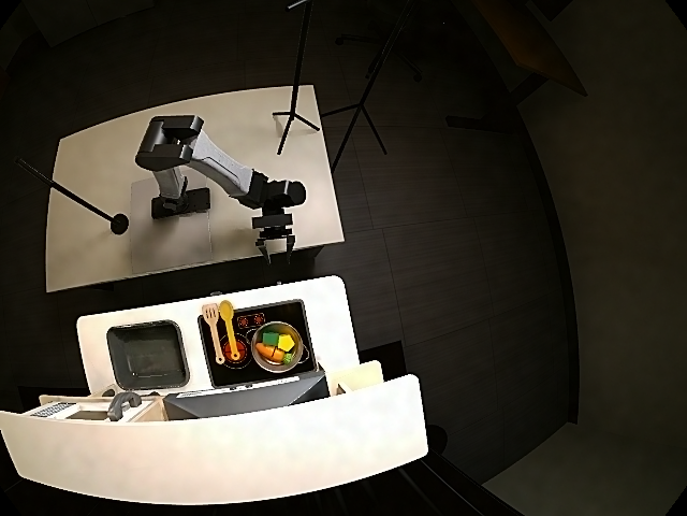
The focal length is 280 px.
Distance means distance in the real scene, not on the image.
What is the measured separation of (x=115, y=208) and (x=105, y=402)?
67.5cm

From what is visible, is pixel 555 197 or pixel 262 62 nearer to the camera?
pixel 262 62

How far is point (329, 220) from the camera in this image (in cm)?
88.7

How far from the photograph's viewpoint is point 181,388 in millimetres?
598

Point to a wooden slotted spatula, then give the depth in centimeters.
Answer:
[210, 309], 64.1 centimeters

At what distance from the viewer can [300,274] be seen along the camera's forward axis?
126.9 centimetres

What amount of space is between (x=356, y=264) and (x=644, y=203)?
1.743 m

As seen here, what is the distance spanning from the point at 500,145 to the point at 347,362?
1863 millimetres

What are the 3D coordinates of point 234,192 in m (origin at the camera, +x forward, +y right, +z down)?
(0.585, -0.241, -0.143)

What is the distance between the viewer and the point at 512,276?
1.552 metres

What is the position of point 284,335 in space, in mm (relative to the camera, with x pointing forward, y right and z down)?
(642, -138, 183)

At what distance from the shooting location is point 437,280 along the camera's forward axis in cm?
142.2

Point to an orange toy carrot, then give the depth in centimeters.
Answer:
(271, 349), 63.2 centimeters

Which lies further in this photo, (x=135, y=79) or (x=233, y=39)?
(x=233, y=39)

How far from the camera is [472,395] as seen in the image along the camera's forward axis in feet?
4.495

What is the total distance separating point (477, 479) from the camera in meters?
1.293

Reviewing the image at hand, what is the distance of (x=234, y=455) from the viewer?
265mm

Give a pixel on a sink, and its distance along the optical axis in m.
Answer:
(145, 357), 0.635 m

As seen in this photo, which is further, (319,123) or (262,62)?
(262,62)

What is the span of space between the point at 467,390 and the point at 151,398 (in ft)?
4.976
